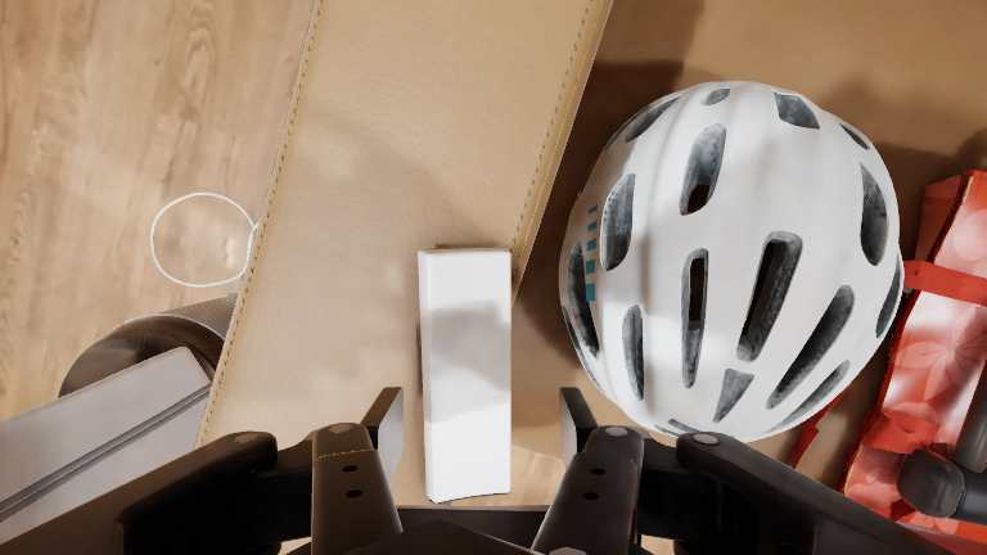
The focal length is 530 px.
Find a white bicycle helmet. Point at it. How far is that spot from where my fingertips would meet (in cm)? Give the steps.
Where the fingertips would meet: pixel (482, 416), depth ≈ 16.6 cm
White bicycle helmet: pixel (776, 139), depth ≈ 29.7 cm
Ahead = object depth − fingertip depth = 29.7 − 16.6 = 13.1 cm
Right of the fingertips ≈ 16.3 cm
Down from the fingertips ≈ -12.1 cm
Straight-line distance = √(ahead² + right² + down²) = √(13.1² + 16.3² + (-12.1)²) = 24.2 cm
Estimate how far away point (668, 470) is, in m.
0.110
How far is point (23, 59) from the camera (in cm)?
85.2
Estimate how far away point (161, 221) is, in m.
0.876
